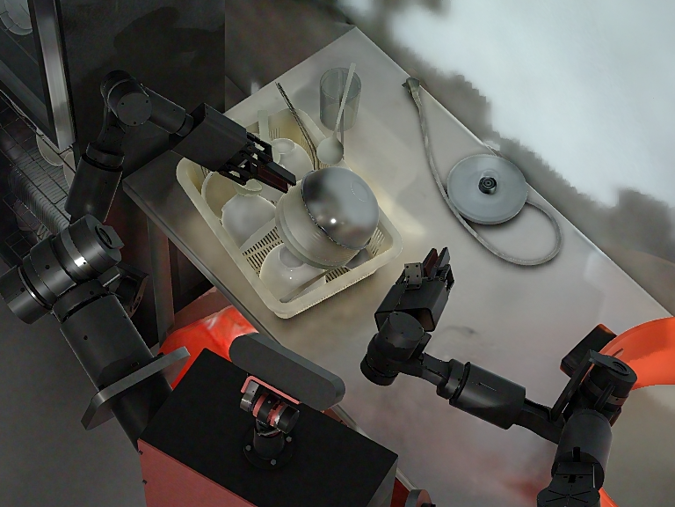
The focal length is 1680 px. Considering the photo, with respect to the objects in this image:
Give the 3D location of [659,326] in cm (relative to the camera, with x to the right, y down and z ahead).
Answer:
(53.9, 12.1, 282.1)

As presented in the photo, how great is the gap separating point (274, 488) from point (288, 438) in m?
0.070

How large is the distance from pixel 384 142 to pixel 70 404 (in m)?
1.037

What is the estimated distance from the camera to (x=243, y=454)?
227.1 cm

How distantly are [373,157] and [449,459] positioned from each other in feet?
2.111

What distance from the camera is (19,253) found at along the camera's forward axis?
3.928 metres

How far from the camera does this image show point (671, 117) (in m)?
2.741

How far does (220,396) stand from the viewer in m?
2.315

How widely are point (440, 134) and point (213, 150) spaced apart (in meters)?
0.603

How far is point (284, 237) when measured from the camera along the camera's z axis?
299.0cm

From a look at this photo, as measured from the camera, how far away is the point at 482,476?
9.506 feet

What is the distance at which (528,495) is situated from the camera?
9.458ft

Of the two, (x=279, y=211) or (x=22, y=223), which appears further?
(x=22, y=223)

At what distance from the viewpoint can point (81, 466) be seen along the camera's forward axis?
3.720 m

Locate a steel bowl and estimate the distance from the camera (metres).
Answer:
[333,208], 2.930 metres

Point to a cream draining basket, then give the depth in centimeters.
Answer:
(192, 180), 311.2 centimeters

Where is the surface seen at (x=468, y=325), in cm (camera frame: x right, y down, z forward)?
(23.7, 13.0, 305.3)

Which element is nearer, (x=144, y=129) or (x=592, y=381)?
(x=592, y=381)

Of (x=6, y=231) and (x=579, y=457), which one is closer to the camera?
(x=579, y=457)
